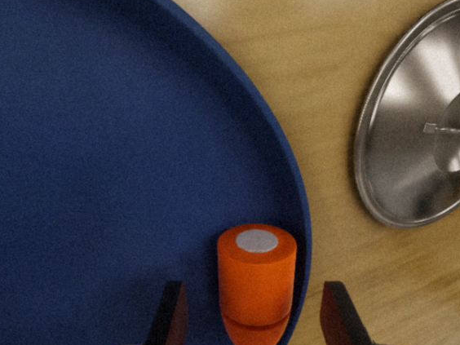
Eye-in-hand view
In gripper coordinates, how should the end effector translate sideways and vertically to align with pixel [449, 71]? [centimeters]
8.9 centimeters right; 8.1 centimeters up
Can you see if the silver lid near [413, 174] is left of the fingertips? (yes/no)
no
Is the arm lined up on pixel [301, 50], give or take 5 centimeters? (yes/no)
no
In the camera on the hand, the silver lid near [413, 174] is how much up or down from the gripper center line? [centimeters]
3.3 centimeters up
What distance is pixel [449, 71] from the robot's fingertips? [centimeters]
around 13.2 centimeters
